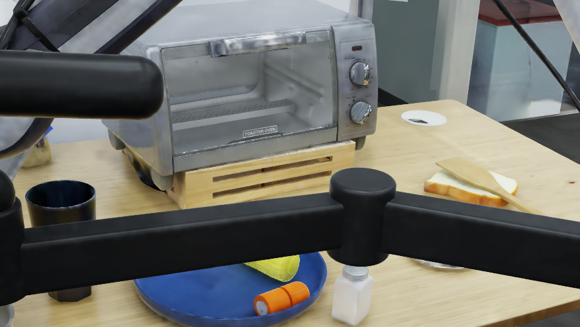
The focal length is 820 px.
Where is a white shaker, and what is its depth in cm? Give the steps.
Pixel: (345, 304)
Edges: (333, 293), (370, 297)
Size in pixels = sqrt((370 - 333)^2 + (297 - 293)^2) = 37 px
Real size: about 4.6 cm
Distance = focal length * real size / size in pixels = 820 * 4.6 / 37 = 101.9 cm
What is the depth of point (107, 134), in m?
1.499
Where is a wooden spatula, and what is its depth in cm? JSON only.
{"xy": [467, 171], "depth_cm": 133.9}
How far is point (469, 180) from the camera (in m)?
1.311
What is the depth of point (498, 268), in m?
0.476
